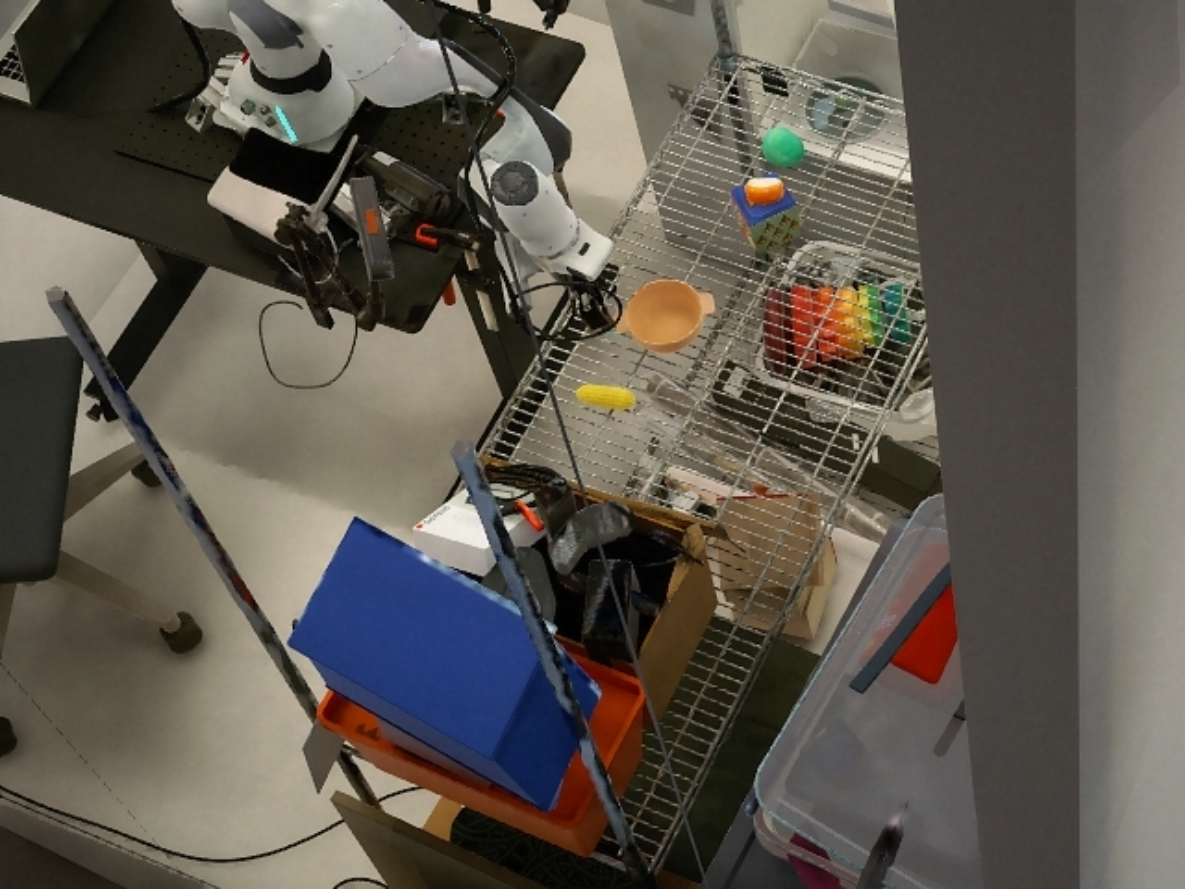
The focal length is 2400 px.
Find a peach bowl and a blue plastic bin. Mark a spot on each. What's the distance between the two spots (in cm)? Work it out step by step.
Peach bowl: pixel (665, 308), depth ≈ 370.1 cm
Blue plastic bin: pixel (376, 623), depth ≈ 292.5 cm
Difference in the image plane ≈ 54.5 cm
Depth difference = 370.1 - 292.5 = 77.6 cm
Straight-line distance = √(difference in the image plane² + depth difference²) = √(54.5² + 77.6²) = 94.8 cm
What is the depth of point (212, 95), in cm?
392.9
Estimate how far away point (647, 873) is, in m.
3.267
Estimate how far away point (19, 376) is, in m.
4.102
